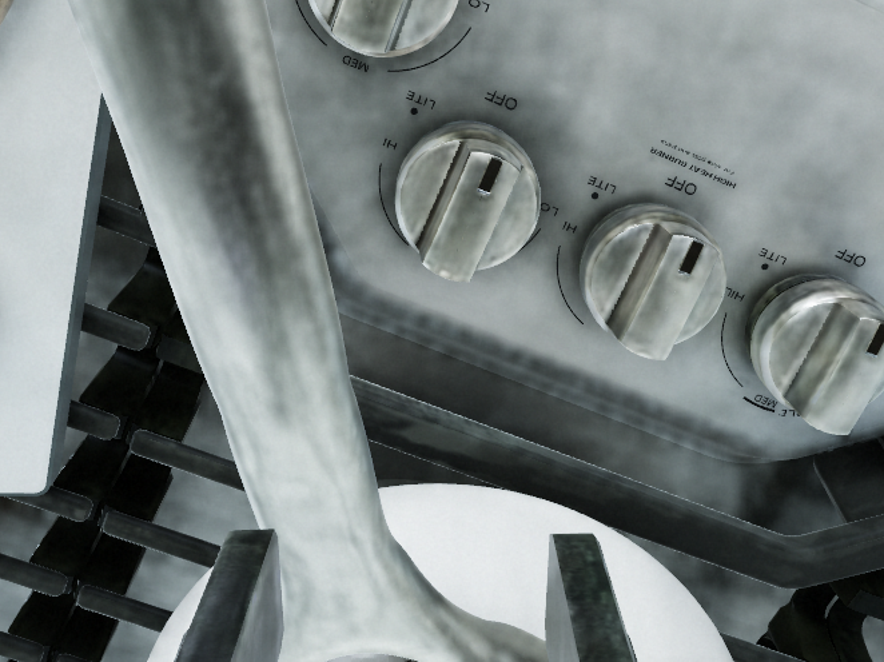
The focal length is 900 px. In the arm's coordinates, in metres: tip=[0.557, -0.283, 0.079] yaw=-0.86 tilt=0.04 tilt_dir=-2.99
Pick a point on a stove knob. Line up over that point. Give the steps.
Stove knob: at (641, 247)
Spot straight below the gripper: (430, 269)
Error right in the picture ≈ 0.062 m
Error up in the picture ≈ 0.001 m
Picture right, in the arm's axes = (cos(yaw), sin(yaw)) = (cos(-0.86), sin(-0.86)) = (0.652, -0.758)
Picture up, in the arm's axes = (-sin(yaw), cos(yaw)) = (0.758, 0.652)
Move = error right × picture right + error up × picture up = 0.062 × (0.652, -0.758) + 0.001 × (0.758, 0.652) = (0.041, -0.046) m
Target = tip + move = (0.557, -0.283) + (0.041, -0.046) = (0.598, -0.329) m
Length of the move = √(0.041² + (-0.046)²) = 0.062 m
Lined up already (within 0.02 m)? 0.062 ≥ 0.02, so no
